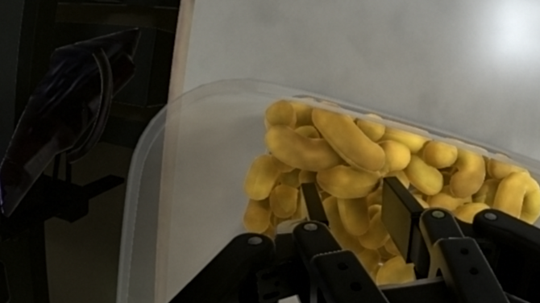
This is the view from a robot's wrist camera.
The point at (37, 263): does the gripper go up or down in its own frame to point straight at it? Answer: down
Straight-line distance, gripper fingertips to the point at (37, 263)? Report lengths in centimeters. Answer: 29.9
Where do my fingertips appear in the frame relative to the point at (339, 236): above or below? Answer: above
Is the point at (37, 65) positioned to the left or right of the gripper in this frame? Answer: left
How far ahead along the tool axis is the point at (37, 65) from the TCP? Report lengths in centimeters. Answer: 12.6
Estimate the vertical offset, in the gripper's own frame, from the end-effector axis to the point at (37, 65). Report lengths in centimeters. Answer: up 5.4
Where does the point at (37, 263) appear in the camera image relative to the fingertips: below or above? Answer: below
